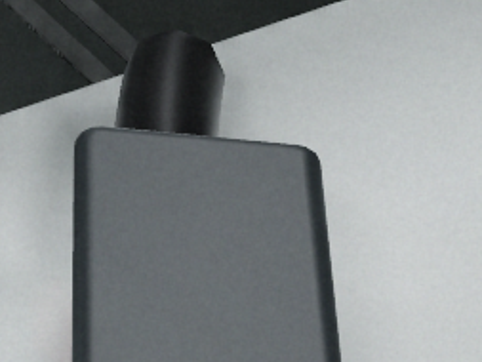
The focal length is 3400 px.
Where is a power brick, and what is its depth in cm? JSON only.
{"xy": [183, 235], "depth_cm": 52.8}
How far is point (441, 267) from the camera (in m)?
0.574
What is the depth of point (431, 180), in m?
0.594
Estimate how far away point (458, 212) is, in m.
0.586
